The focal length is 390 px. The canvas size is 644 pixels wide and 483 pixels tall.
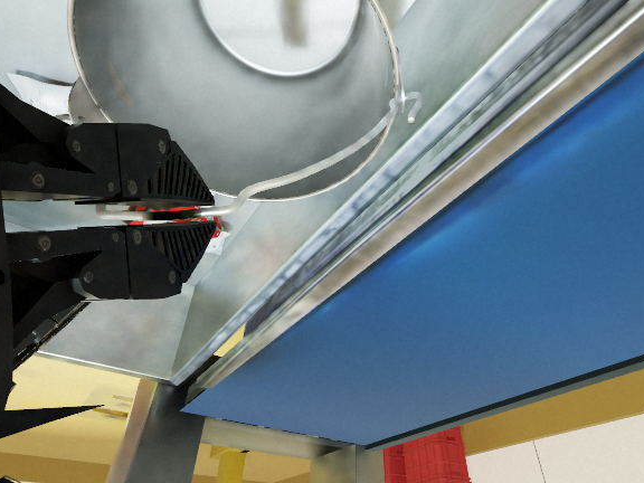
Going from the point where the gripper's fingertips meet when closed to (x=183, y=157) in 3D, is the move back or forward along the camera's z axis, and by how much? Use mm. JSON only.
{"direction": "back", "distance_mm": 32}

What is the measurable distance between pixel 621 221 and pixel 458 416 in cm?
58.2

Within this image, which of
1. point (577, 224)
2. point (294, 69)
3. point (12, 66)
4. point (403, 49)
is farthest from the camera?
point (12, 66)

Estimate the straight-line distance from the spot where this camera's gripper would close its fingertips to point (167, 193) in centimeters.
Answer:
4.7

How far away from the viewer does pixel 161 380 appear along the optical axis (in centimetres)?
80.8

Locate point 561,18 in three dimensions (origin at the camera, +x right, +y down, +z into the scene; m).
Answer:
(0.169, -0.157, 0.266)

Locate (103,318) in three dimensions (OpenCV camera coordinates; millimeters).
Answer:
(-432, 152, 802)

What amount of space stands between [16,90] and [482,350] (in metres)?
0.773

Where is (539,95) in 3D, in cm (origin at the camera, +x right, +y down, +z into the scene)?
(14.4, -9.7, 25.1)

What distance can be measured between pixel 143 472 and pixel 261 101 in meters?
0.682

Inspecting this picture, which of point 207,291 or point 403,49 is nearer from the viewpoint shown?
point 403,49

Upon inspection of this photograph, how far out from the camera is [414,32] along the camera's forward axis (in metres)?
0.430

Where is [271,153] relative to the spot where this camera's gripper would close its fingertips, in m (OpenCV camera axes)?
(0.017, -0.076, 0.198)

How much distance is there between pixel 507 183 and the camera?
0.320 metres

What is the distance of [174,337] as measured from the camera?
2.815 feet

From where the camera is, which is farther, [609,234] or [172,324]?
[172,324]

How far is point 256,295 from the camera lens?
0.553 m

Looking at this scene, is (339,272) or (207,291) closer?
(339,272)

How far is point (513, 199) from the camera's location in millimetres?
333

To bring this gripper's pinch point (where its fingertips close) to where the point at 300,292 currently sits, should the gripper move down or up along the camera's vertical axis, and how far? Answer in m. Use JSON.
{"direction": "down", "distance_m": 0.073}

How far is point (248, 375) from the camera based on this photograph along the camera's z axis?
0.654m

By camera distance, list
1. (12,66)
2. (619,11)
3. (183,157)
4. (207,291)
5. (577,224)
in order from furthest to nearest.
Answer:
(207,291)
(12,66)
(577,224)
(619,11)
(183,157)

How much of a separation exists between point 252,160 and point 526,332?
42.0cm

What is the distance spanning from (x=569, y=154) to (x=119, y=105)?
360 mm

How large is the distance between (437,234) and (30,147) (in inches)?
12.80

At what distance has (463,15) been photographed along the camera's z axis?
351mm

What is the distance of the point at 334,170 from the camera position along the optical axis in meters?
0.358
